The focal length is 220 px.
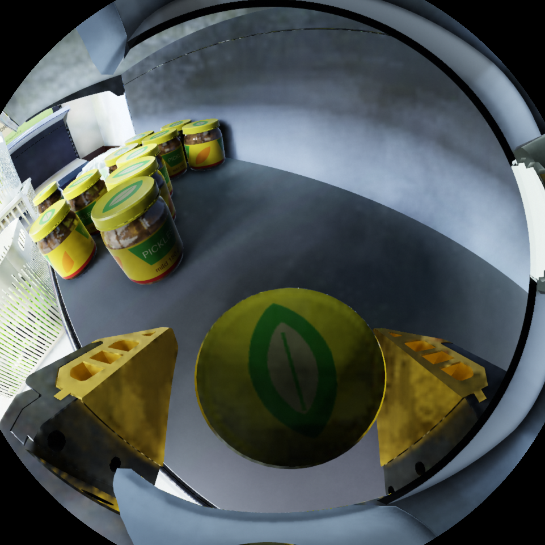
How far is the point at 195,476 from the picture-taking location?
0.087m

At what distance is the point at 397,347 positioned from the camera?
0.069 m

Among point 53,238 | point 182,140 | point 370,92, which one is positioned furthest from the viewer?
point 182,140

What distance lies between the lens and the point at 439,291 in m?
0.170

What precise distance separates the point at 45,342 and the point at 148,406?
47.5 centimetres

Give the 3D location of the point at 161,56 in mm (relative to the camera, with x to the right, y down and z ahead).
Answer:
(-226, -442, 236)

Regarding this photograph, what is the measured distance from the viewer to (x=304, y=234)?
22.0 centimetres

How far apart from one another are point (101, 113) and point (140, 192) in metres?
1.201

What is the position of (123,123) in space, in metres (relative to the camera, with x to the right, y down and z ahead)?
(-0.629, -0.634, 0.604)

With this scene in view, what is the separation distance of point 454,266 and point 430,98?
0.191 m

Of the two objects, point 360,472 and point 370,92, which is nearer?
point 360,472

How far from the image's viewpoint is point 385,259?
0.197m

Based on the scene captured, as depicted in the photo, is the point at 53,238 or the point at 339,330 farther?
the point at 53,238

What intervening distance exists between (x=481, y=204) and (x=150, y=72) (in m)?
0.653

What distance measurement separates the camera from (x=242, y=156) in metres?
0.344

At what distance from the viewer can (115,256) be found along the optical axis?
0.146 m

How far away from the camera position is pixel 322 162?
27.2cm
